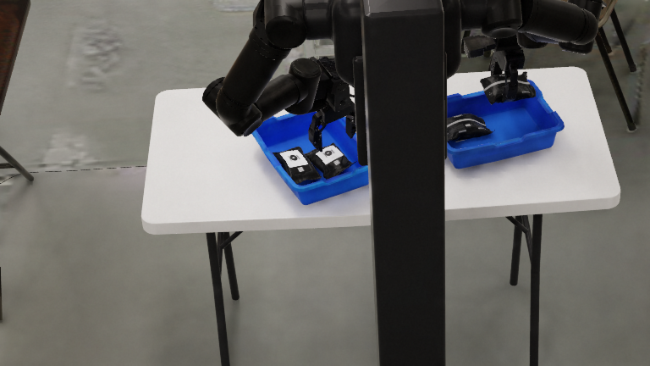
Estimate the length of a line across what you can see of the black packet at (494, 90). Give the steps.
Real size ≈ 7.5 cm
Edge pixels: (491, 76), (498, 103)
Size in the image = √((498 − 491)² + (103 − 76)²) = 28 px
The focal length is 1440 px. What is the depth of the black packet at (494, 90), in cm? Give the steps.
Depth = focal length × real size / size in the image = 1440 × 7.5 / 28 = 385.7 cm
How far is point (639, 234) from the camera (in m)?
4.579
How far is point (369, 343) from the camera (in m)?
4.264
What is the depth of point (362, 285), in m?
4.462
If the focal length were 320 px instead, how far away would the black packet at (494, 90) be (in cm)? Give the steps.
Depth = focal length × real size / size in the image = 320 × 7.5 / 28 = 85.7 cm
